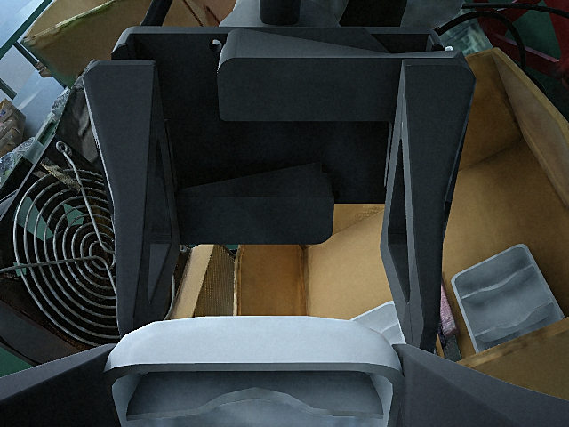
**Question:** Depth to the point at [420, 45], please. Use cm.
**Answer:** 19.5

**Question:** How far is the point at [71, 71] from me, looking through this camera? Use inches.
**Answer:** 29.5

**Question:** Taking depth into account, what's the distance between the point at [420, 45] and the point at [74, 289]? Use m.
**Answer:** 0.245

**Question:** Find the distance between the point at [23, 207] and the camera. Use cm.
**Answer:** 100.5

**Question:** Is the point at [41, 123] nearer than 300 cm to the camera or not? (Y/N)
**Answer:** Y

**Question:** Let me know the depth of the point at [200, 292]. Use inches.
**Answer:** 16.1

